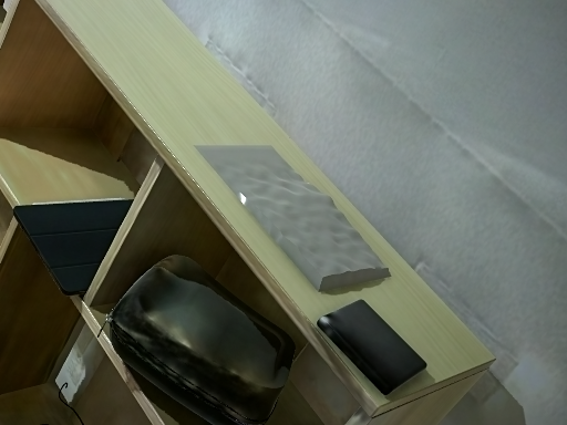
Of the grey slab located at (249, 168) and the small wallet located at (366, 324), which sits deeper in the scene?
=> grey slab
Is the separation between the black pouch located at (230, 346) and the camera under 46 centimetres? True or false?
=> False
What's the range from the camera to point (394, 17)? (in centimetres) Round it.
=> 110
i need the depth for point (485, 172)
(in centimetres) Round it.
=> 103
The small wallet located at (366, 324) is how far from the grey slab located at (249, 168)? (in centimetres) Round it.
=> 28
